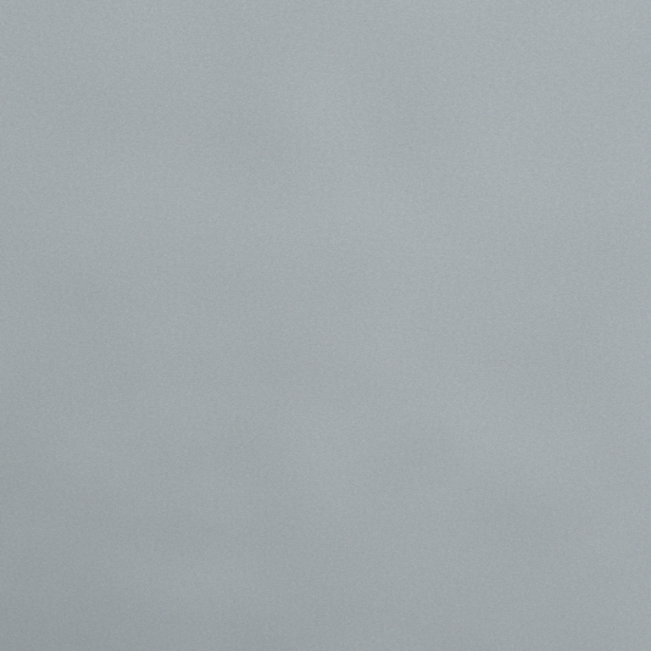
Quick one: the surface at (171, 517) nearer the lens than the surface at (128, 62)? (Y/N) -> N.
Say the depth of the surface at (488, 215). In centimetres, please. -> 78.0 cm.
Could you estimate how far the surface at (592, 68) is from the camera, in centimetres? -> 72.1 cm.
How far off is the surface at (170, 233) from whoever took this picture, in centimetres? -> 81.0 cm.
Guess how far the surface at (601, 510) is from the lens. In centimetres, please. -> 90.0 cm.
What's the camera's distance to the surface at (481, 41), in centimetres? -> 71.9 cm.
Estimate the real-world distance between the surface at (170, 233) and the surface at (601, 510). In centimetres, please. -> 62.3 cm.
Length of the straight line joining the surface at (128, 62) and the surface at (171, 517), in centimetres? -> 56.1 cm.
